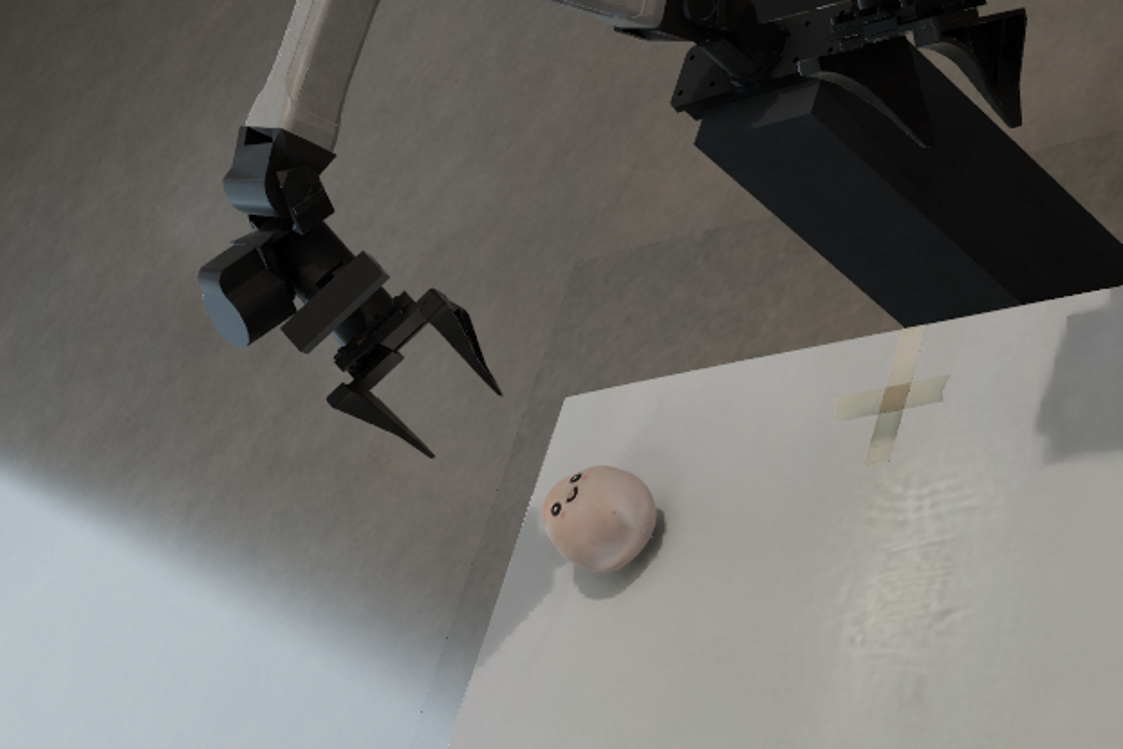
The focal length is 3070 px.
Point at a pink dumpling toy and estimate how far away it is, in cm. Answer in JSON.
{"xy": [618, 508], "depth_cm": 248.1}
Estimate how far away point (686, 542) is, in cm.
248.4
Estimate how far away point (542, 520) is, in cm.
253.3
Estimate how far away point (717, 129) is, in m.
2.762
